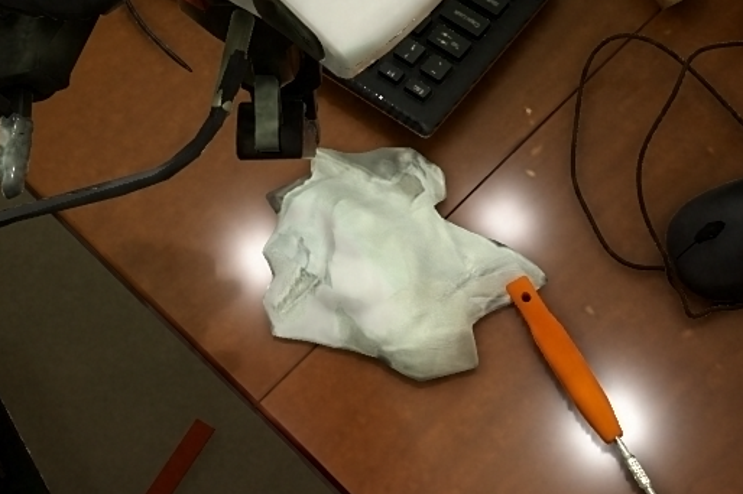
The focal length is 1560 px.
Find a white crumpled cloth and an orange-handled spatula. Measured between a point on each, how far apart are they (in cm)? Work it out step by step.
White crumpled cloth: pixel (364, 269), depth ≈ 86.6 cm
Orange-handled spatula: pixel (599, 413), depth ≈ 82.2 cm
Offset in the image plane ≈ 14.4 cm
Depth offset = 86.6 − 82.2 = 4.4 cm
Total distance = √(offset in the image plane² + depth offset²) = √(14.4² + 4.4²) = 15.1 cm
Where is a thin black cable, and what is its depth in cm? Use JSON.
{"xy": [573, 155], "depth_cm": 89.1}
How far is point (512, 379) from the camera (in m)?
0.845
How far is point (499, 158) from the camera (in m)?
0.897
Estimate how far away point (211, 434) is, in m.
1.648
